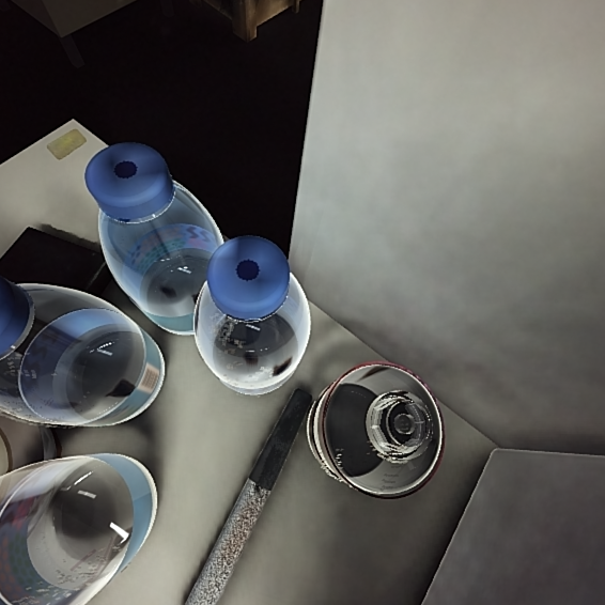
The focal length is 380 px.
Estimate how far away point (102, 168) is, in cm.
15.2
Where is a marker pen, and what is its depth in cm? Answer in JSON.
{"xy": [217, 573], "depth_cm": 21.7}
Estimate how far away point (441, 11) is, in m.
0.094
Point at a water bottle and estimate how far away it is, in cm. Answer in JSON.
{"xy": [71, 363], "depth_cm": 15.7}
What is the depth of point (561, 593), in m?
0.153
